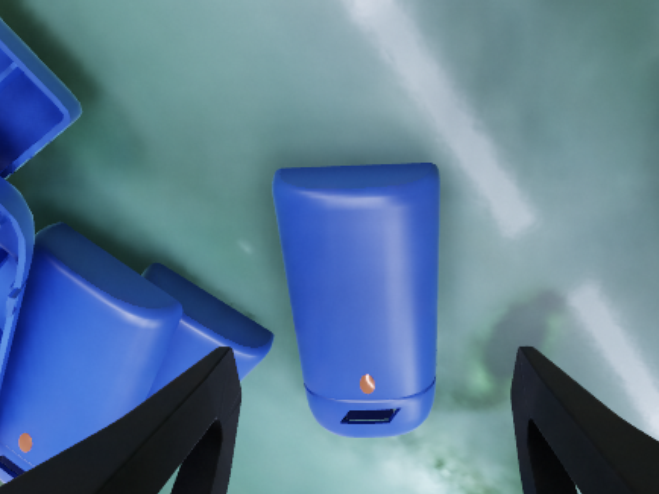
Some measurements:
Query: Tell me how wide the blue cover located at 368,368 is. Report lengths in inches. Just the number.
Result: 1.6
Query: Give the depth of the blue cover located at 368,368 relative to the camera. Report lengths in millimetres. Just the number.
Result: 164
